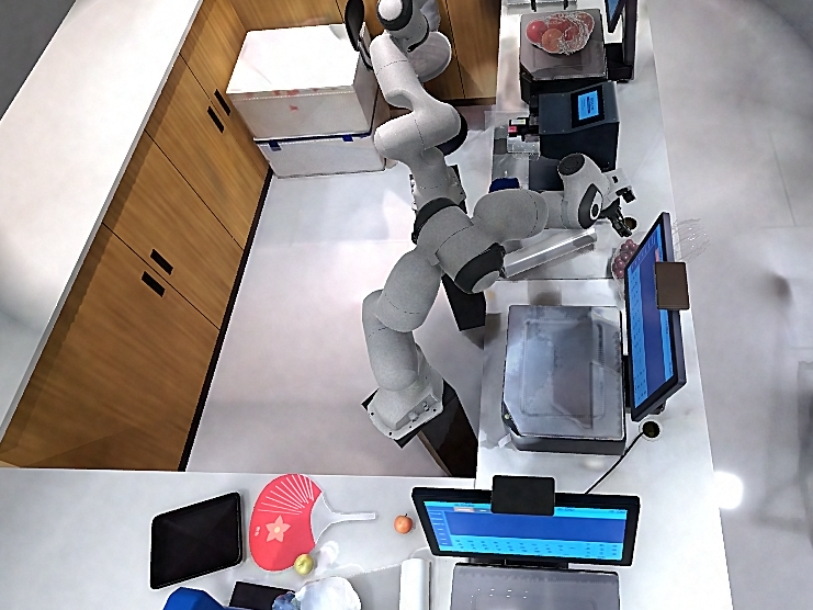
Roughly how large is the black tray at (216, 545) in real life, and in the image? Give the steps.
Actual size ≈ 23.9 cm
Edges: (150, 554), (242, 526)
Apparent size = √((242 − 150)² + (554 − 526)²) = 96 px
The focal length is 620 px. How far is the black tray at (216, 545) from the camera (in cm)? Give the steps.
Depth = focal length × actual size ÷ apparent size = 620 × 23.9 ÷ 96 = 154.4 cm
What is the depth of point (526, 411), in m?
1.530
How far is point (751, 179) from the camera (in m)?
2.978
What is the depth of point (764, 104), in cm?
321.5
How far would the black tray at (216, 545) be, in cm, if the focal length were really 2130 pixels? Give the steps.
Depth = focal length × actual size ÷ apparent size = 2130 × 23.9 ÷ 96 = 530.3 cm
